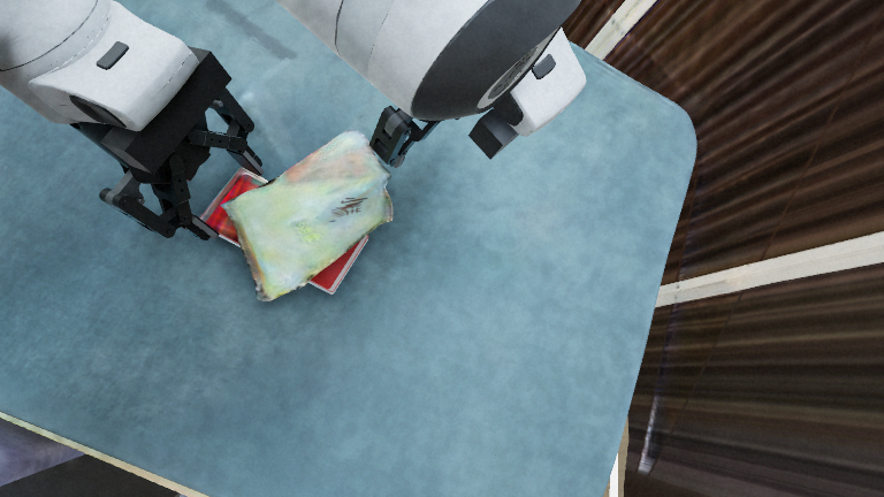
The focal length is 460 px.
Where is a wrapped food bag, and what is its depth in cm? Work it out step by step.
Location: (351, 185)
Edges: (244, 256), (388, 170)
Size in the image = √((388 - 244)² + (256 - 170)²) = 168 px
True size ≈ 16.9 cm
Distance = focal length × true size / size in the image = 460 × 16.9 / 168 = 46.3 cm
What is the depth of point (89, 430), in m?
0.419
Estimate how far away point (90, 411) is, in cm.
42.3
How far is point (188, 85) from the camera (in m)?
0.312
